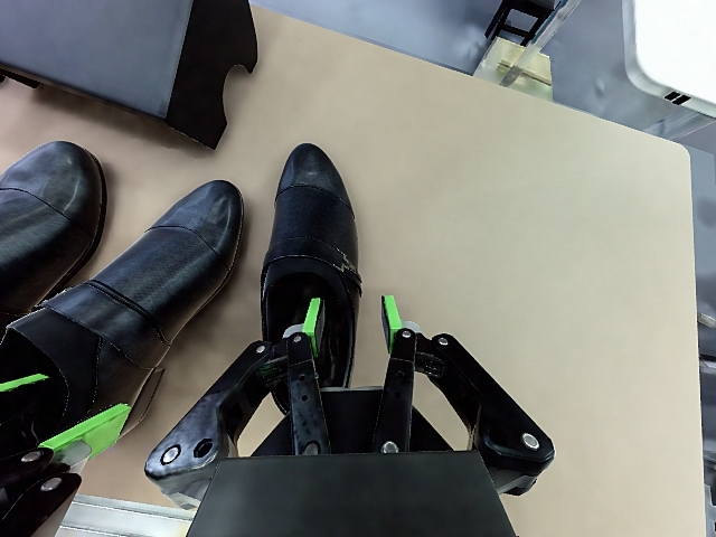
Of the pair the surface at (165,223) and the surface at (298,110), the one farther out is the surface at (298,110).
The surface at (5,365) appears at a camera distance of fourteen centimetres.
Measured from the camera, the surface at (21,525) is seven centimetres away.
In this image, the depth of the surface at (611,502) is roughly twenty-five centimetres.
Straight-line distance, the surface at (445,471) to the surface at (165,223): twenty-seven centimetres.
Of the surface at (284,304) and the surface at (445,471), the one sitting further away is the surface at (284,304).
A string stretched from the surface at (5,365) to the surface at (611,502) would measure fifty-nine centimetres.
